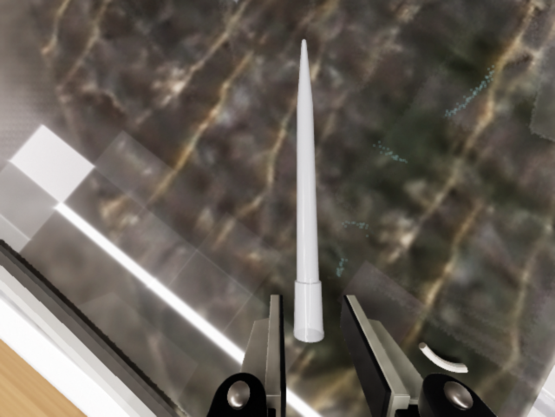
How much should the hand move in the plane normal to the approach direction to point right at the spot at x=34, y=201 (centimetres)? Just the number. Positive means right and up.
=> (-14.4, 4.2)
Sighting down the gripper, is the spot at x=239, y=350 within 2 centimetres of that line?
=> No.
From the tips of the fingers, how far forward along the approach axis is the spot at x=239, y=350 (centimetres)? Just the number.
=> 0.6
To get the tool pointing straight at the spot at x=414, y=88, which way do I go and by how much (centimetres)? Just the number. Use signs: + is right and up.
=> (6.1, 10.2)
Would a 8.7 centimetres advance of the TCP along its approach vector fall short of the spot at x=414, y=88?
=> No.
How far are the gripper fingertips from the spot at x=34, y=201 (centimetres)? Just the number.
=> 15.4
